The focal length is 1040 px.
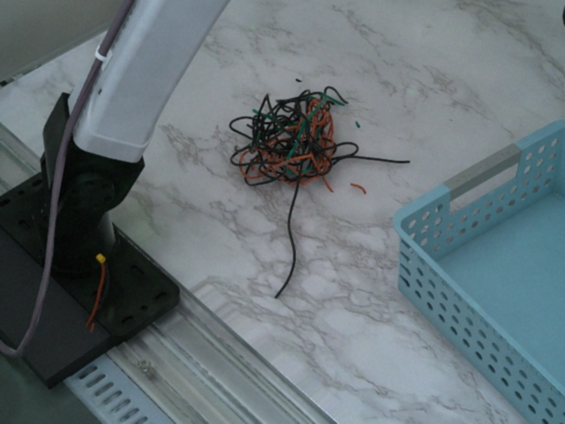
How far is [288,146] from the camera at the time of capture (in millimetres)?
959

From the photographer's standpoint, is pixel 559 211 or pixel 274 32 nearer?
pixel 559 211

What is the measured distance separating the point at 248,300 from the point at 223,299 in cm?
2.1

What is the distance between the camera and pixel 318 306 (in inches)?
35.02

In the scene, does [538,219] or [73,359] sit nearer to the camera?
[73,359]

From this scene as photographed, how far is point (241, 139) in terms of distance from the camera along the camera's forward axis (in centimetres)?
102.7

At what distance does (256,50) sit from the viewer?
3.664ft

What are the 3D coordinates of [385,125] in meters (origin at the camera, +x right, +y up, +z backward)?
(0.103, 0.086, -1.038)

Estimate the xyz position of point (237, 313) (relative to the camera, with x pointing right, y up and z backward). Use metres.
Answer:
(-0.038, -0.086, -0.886)

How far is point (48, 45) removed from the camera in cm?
118.3

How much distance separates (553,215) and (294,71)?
1.030ft

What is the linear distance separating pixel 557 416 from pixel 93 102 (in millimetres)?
413

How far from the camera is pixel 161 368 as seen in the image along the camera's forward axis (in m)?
0.85

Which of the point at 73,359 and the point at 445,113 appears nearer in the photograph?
the point at 73,359

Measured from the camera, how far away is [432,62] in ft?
3.62

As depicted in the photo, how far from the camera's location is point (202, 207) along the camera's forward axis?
0.97 metres

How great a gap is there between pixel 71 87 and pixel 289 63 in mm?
230
